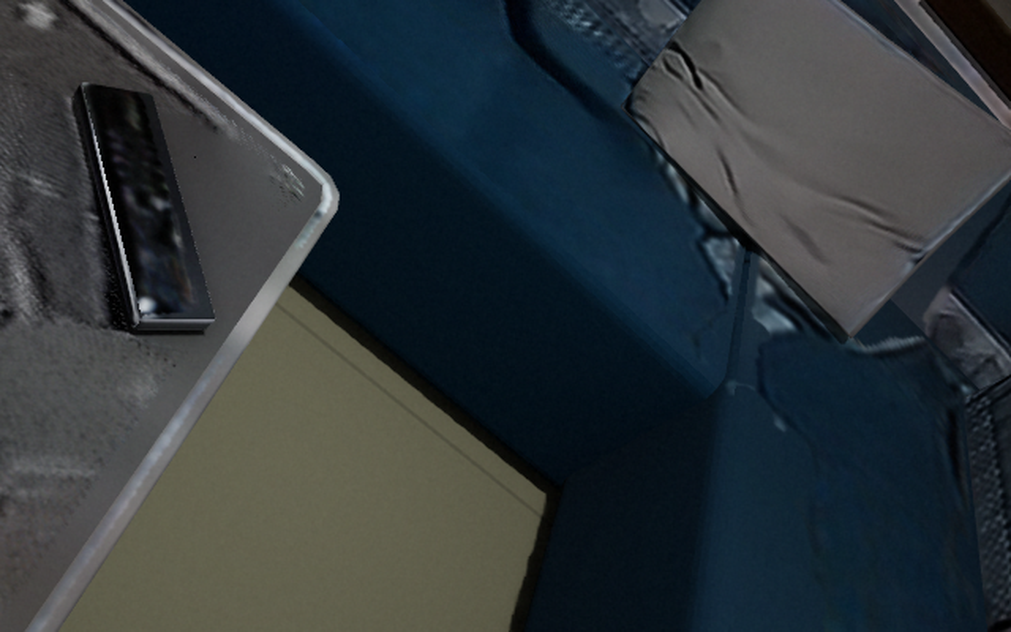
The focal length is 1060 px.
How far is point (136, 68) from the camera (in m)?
0.659
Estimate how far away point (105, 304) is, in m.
0.561
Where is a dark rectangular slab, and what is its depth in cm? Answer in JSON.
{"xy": [161, 225], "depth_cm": 59.0}
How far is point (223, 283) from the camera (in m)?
0.621
